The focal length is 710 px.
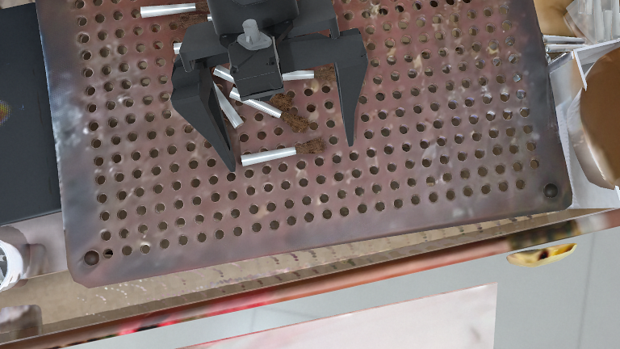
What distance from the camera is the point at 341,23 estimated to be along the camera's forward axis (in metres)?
0.565

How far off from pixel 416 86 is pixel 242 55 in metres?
0.215

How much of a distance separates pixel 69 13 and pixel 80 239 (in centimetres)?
17.6

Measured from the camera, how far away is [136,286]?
59.4 cm

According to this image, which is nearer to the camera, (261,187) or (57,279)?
(261,187)

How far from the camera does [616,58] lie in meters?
0.515

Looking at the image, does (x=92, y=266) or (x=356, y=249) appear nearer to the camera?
(x=92, y=266)

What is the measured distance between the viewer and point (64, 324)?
58.9cm

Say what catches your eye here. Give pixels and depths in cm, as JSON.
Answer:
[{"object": "reddish-brown perforated plate", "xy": [80, 165], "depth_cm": 54.3}]

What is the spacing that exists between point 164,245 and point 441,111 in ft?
0.833

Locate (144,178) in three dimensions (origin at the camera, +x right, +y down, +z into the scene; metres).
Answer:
(-0.126, 0.003, 0.545)

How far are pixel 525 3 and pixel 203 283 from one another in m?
0.347

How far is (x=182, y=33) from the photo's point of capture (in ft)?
1.834

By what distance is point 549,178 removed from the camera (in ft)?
1.825

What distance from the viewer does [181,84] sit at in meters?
0.477

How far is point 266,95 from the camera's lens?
39.4 centimetres

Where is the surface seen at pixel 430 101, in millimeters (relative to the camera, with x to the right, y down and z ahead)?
(95, -58, 561)
